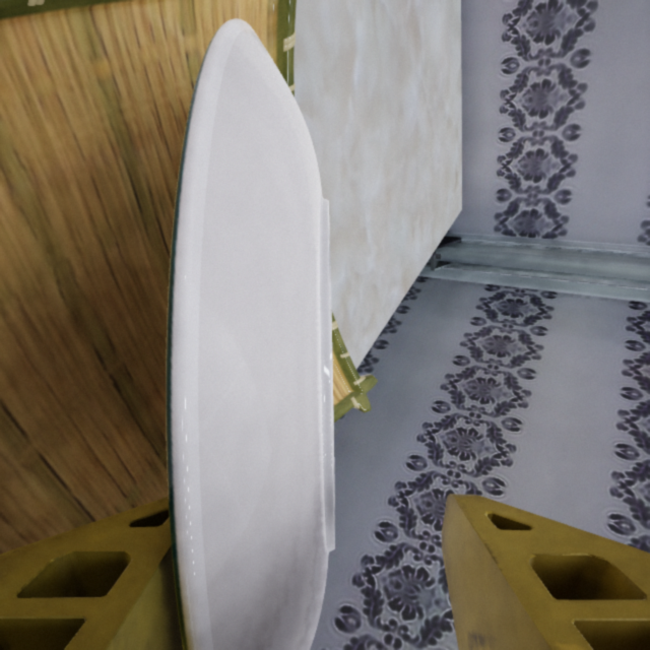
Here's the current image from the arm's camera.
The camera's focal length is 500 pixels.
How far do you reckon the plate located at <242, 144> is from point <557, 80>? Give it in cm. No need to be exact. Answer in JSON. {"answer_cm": 45}
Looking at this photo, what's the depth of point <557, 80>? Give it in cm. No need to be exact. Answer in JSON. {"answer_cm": 43}
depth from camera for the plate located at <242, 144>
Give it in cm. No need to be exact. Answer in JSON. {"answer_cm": 8}
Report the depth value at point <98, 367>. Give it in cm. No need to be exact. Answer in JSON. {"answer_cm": 16}
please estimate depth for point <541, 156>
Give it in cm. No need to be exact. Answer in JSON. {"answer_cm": 48}
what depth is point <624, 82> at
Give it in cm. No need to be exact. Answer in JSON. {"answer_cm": 41}
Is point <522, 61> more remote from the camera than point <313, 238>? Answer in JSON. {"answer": true}
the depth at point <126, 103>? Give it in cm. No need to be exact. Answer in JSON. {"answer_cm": 14}
